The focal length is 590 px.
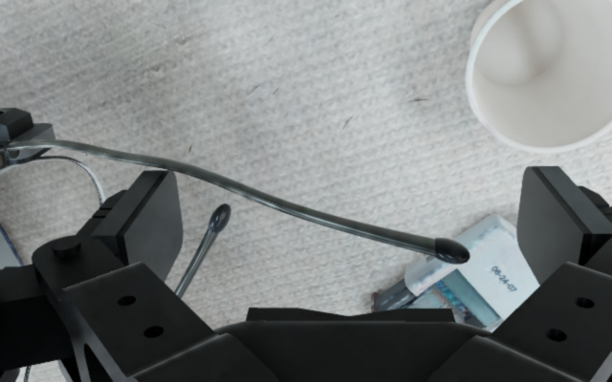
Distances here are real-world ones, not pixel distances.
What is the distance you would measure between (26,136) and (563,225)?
16.3 cm

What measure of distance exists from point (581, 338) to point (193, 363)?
4.6 cm

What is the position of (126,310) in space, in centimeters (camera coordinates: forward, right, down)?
(7.9, -2.4, 1.6)

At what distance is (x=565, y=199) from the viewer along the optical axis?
0.396ft

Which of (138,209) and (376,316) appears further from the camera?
(138,209)

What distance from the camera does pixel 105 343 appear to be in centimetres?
7.3

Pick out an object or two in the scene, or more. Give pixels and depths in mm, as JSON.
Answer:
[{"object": "eyeglasses", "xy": [74, 191], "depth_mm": 208}]

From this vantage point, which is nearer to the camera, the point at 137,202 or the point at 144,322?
the point at 144,322

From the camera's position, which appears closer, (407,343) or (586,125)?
(407,343)

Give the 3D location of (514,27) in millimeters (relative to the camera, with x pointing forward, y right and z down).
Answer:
(329, 117, -92)

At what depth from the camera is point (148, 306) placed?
80 mm

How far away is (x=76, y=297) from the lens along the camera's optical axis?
8.3 centimetres

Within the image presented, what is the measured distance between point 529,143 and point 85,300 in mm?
236

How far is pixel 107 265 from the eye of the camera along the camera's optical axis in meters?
0.10

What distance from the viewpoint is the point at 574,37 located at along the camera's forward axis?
12.27 inches

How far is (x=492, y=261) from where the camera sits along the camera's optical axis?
36.3 cm

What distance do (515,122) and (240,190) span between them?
205 millimetres

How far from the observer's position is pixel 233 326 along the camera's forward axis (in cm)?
8.6
